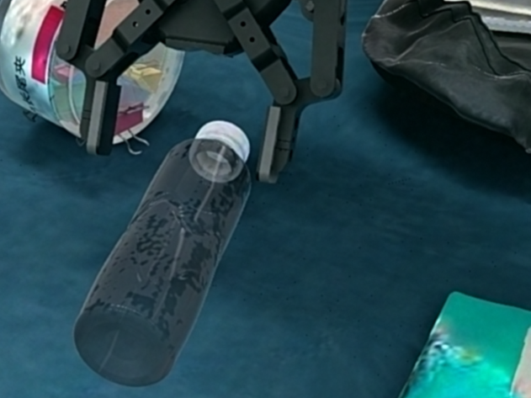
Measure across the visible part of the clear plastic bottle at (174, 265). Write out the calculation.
True size ≈ 5.1 cm
Edge pixels: (120, 238), (210, 283)
Apparent size = √((210 - 120)² + (283 - 238)²) = 101 px
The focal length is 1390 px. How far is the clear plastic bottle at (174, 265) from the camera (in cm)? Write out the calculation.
Distance from the camera = focal length × true size / apparent size = 1390 × 5.1 / 101 = 70.2 cm
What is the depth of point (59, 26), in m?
0.792
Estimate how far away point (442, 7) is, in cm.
81.4
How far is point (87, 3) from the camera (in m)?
0.717
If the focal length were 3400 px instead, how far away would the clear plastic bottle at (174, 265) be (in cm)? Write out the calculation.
Distance from the camera = focal length × true size / apparent size = 3400 × 5.1 / 101 = 171.7 cm
